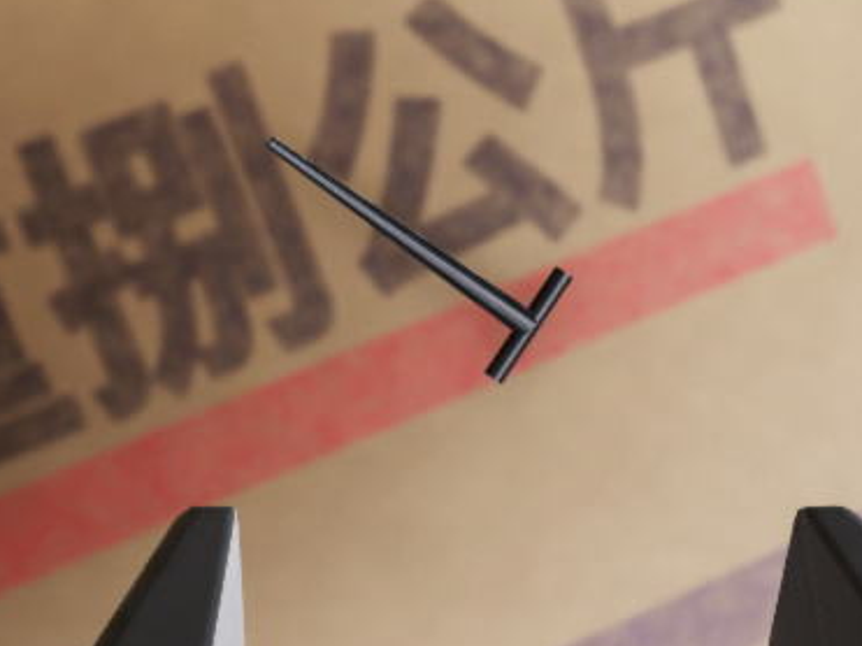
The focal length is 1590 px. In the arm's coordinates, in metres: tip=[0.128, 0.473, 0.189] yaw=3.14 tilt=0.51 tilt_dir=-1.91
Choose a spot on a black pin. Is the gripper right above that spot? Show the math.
Black pin: at (526, 321)
Where the gripper would land: (185, 164)
Error right in the picture ≈ 0.072 m
Error up in the picture ≈ -0.035 m
Picture right, in the arm's axes = (cos(yaw), sin(yaw)) = (cos(3.14), sin(3.14)) = (-1.000, 0.002)
Picture up, in the arm's axes = (-sin(yaw), cos(yaw)) = (-0.002, -1.000)
Move = error right × picture right + error up × picture up = 0.072 × (-1.000, 0.002) + (-0.035) × (-0.002, -1.000) = (-0.072, 0.035) m
New position = tip + move = (0.128, 0.473) + (-0.072, 0.035) = (0.056, 0.508) m
Distance to move = √((-0.072)² + 0.035²) = 0.080 m
Lined up (within 0.02 m)? 0.080 ≥ 0.02, so no
